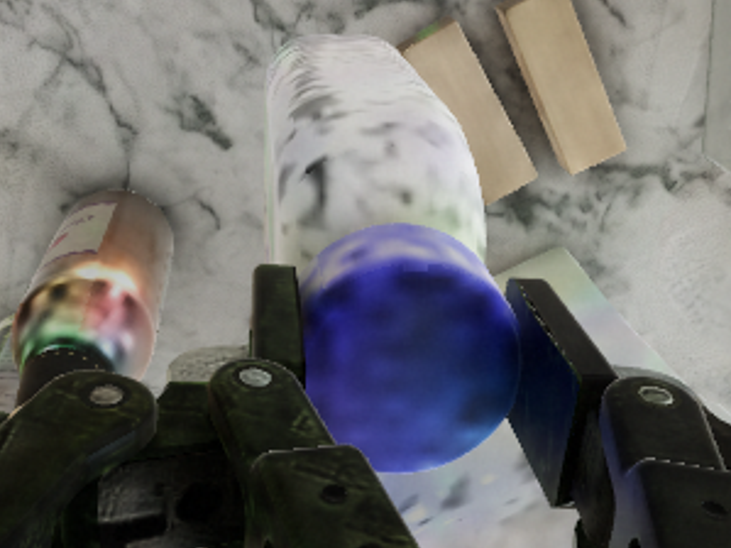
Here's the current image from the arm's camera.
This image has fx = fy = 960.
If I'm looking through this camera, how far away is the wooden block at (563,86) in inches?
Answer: Around 15.4 inches.
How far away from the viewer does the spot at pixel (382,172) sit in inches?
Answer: Around 6.7 inches.
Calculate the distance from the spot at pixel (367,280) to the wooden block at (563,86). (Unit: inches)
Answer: Around 10.4 inches.
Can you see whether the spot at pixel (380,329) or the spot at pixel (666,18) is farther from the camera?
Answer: The spot at pixel (666,18).
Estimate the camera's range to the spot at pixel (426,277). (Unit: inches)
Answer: Around 5.9 inches.
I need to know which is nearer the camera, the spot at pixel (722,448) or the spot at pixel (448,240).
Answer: The spot at pixel (722,448).
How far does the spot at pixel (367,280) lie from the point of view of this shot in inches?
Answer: Around 5.9 inches.
